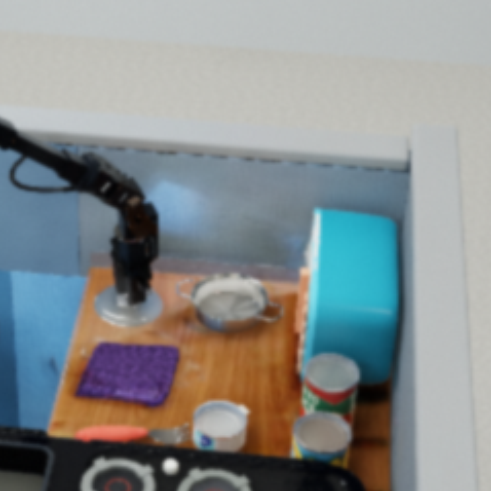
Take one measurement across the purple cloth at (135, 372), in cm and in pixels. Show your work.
Real size ≈ 11.5 cm
Endpoints: (86, 366), (174, 377)
Apparent size = √((174 − 86)² + (377 − 366)²) = 89 px
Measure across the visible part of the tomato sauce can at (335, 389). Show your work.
Real size ≈ 6.4 cm
Endpoints: (304, 385), (357, 392)
Apparent size = √((357 − 304)² + (392 − 385)²) = 53 px
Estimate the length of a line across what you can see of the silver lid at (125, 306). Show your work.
Real size ≈ 9.1 cm
Endpoints: (95, 303), (161, 310)
Apparent size = √((161 − 95)² + (310 − 303)²) = 66 px
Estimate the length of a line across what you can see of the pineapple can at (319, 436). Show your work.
Real size ≈ 6.6 cm
Endpoints: (293, 432), (348, 442)
Apparent size = √((348 − 293)² + (442 − 432)²) = 56 px
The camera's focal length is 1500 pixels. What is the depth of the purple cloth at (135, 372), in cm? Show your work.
Depth = focal length × real size ÷ apparent size = 1500 × 11.5 ÷ 89 = 193.8 cm
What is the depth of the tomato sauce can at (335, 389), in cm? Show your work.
Depth = focal length × real size ÷ apparent size = 1500 × 6.4 ÷ 53 = 181.1 cm
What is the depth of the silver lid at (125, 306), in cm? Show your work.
Depth = focal length × real size ÷ apparent size = 1500 × 9.1 ÷ 66 = 206.8 cm
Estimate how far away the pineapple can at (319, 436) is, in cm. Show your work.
Depth = focal length × real size ÷ apparent size = 1500 × 6.6 ÷ 56 = 176.8 cm
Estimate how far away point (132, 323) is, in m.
2.006
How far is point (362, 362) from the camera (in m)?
1.864
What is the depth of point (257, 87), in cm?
391.0
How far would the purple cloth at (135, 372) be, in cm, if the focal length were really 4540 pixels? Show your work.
Depth = focal length × real size ÷ apparent size = 4540 × 11.5 ÷ 89 = 586.6 cm
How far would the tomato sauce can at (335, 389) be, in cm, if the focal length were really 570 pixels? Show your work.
Depth = focal length × real size ÷ apparent size = 570 × 6.4 ÷ 53 = 68.8 cm
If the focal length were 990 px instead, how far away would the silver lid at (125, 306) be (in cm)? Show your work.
Depth = focal length × real size ÷ apparent size = 990 × 9.1 ÷ 66 = 136.5 cm
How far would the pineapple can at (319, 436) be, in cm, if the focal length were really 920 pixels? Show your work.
Depth = focal length × real size ÷ apparent size = 920 × 6.6 ÷ 56 = 108.4 cm
